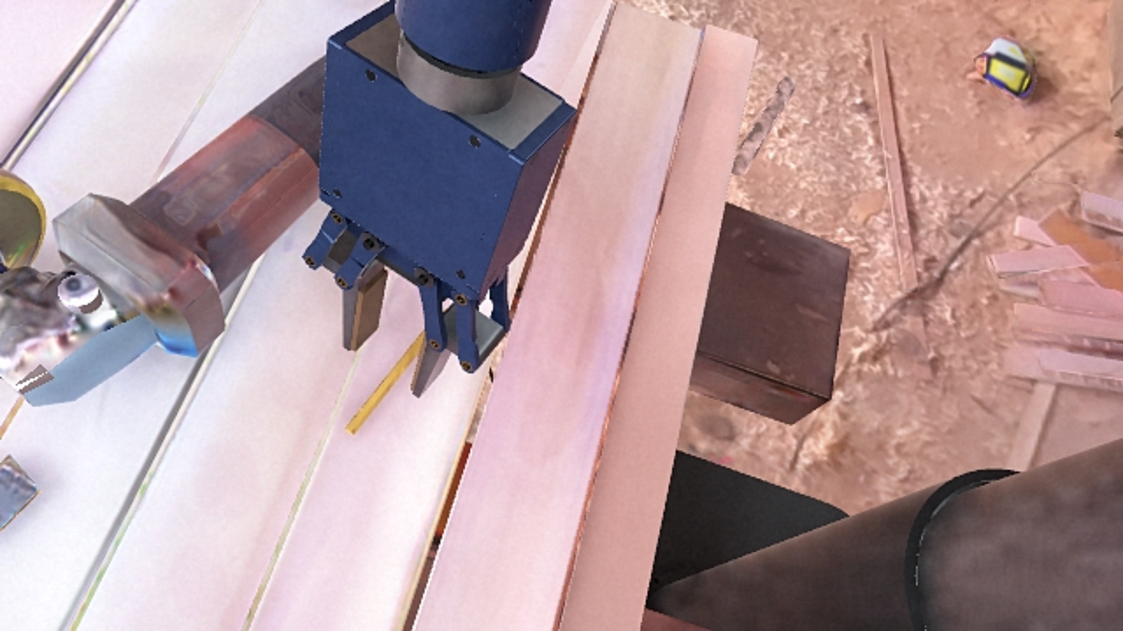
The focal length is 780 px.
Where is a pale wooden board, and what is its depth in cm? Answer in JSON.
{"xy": [495, 510], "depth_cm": 42.1}
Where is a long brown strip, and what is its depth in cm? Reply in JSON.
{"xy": [897, 193], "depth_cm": 185.8}
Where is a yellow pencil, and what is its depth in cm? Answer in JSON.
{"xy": [400, 368], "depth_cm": 43.4}
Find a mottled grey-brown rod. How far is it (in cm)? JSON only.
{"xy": [758, 130], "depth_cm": 71.8}
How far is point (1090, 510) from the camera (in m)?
0.342
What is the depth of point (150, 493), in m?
0.391
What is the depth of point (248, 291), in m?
0.442
